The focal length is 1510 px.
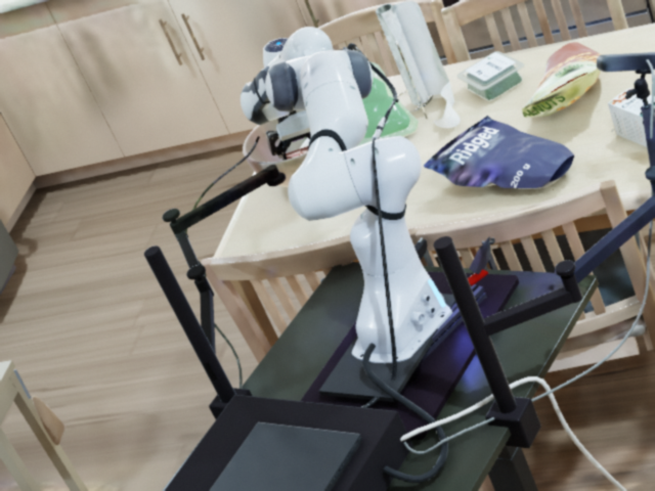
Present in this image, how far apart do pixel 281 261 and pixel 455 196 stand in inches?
17.38

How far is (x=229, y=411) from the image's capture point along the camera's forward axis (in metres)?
2.861

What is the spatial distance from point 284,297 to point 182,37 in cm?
220.9

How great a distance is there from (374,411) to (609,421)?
1.250 m

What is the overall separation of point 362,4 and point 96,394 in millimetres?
1607

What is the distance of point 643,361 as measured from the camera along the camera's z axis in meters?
3.916

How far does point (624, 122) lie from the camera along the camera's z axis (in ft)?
10.957

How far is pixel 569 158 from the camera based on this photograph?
10.955 ft

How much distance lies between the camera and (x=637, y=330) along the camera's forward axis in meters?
3.364

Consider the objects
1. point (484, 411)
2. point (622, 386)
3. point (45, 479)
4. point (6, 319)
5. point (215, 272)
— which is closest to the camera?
point (484, 411)

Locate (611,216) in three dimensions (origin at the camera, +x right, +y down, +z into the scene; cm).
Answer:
(58.9, -6.0, 312.8)

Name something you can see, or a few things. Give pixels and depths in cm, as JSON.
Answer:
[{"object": "paper towel roll", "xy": [400, 21], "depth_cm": 374.1}, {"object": "chair", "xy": [248, 268], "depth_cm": 334.5}, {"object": "dark blue chips bag", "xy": [494, 164], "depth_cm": 335.1}, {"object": "clear plastic container", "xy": [499, 71], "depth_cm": 373.4}]

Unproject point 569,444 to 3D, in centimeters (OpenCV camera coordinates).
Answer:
(60.4, 49.7, 376.6)

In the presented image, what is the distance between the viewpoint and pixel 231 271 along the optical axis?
3374 mm

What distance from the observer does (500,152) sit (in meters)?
3.378

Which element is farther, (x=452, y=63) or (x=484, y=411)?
(x=452, y=63)

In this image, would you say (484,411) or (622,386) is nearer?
(484,411)

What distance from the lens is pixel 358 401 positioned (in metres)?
2.870
